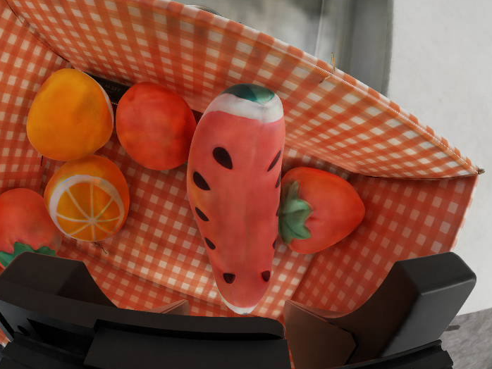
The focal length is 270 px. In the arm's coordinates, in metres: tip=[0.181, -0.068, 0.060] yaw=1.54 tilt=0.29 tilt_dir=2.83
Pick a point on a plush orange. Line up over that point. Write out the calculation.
Plush orange: pixel (94, 195)
Spot straight below the gripper: (236, 303)
Gap right in the picture ≈ -0.076 m
Gap up in the picture ≈ 0.068 m
Picture right, in the arm's axes = (cos(yaw), sin(yaw)) = (cos(1.54), sin(1.54)) = (0.031, 1.000)
Picture up, in the arm's axes = (-sin(yaw), cos(yaw)) = (-1.000, 0.031)
Move = gap right × picture right + gap up × picture up = -0.076 × (0.031, 1.000) + 0.068 × (-1.000, 0.031) = (-0.070, -0.074) m
Goal = tip + move = (0.181, -0.068) + (-0.070, -0.074) = (0.111, -0.142) m
Distance to move = √((-0.070)² + (-0.074)²) = 0.102 m
Lined up before moving (within 0.02 m)? 0.102 ≥ 0.02, so no
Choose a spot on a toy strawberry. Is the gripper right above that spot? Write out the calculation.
Toy strawberry: pixel (315, 209)
Spot straight below the gripper: (236, 303)
Gap right in the picture ≈ 0.042 m
Gap up in the picture ≈ 0.059 m
Picture right, in the arm's axes = (cos(yaw), sin(yaw)) = (cos(1.54), sin(1.54)) = (0.031, 1.000)
Picture up, in the arm's axes = (-sin(yaw), cos(yaw)) = (-1.000, 0.031)
Move = gap right × picture right + gap up × picture up = 0.042 × (0.031, 1.000) + 0.059 × (-1.000, 0.031) = (-0.058, 0.044) m
Goal = tip + move = (0.181, -0.068) + (-0.058, 0.044) = (0.123, -0.024) m
Distance to move = √((-0.058)² + 0.044²) = 0.073 m
Lined up (within 0.02 m)? 0.073 ≥ 0.02, so no
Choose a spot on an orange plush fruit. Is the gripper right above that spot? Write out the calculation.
Orange plush fruit: pixel (65, 101)
Spot straight below the gripper: (236, 303)
Gap right in the picture ≈ -0.090 m
Gap up in the picture ≈ 0.117 m
Picture right, in the arm's axes = (cos(yaw), sin(yaw)) = (cos(1.54), sin(1.54)) = (0.031, 1.000)
Picture up, in the arm's axes = (-sin(yaw), cos(yaw)) = (-1.000, 0.031)
Move = gap right × picture right + gap up × picture up = -0.090 × (0.031, 1.000) + 0.117 × (-1.000, 0.031) = (-0.120, -0.086) m
Goal = tip + move = (0.181, -0.068) + (-0.120, -0.086) = (0.061, -0.154) m
Distance to move = √((-0.120)² + (-0.086)²) = 0.148 m
Lined up (within 0.02 m)? 0.148 ≥ 0.02, so no
